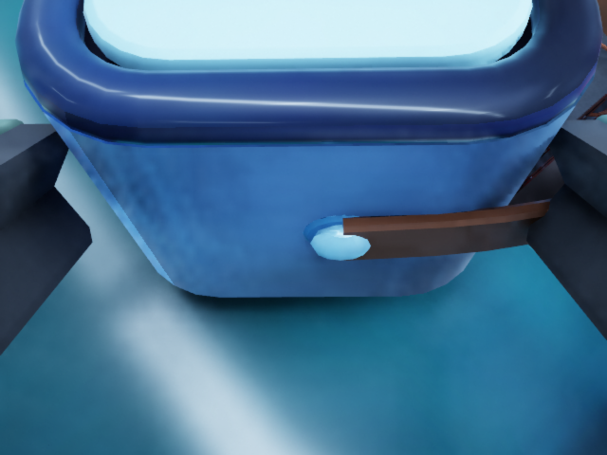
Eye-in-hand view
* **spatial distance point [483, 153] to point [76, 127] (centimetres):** 5.5
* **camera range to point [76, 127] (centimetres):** 7.1
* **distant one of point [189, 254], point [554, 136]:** point [189, 254]
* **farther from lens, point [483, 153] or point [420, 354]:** point [420, 354]
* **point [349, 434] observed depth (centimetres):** 12.2
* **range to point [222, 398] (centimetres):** 12.6
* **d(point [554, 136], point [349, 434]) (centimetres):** 8.0
